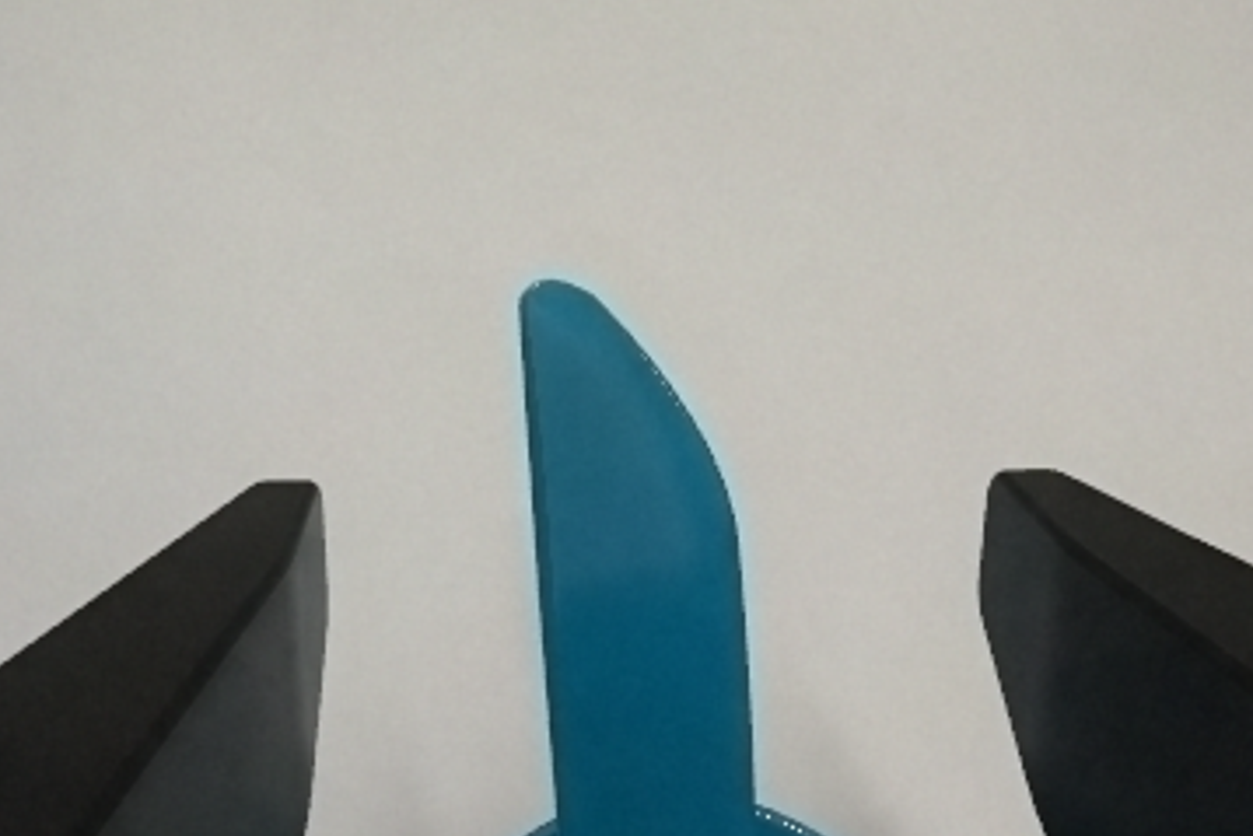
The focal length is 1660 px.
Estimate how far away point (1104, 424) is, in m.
0.24
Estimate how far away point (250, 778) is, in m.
0.09
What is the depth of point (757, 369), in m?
0.25
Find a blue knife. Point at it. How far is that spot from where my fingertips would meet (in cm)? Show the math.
Where the fingertips would meet: at (654, 551), depth ~ 10.9 cm
Blue knife: at (645, 683), depth ~ 13.3 cm
Forward = object depth - fingertip depth = 13.3 - 10.9 = 2.4 cm
Right of the fingertips ~ 0.1 cm
Down from the fingertips ~ 1.5 cm
Total distance = sqrt(forward**2 + right**2 + down**2) = sqrt(2.4**2 + 0.1**2 + 1.5**2) = 2.8 cm
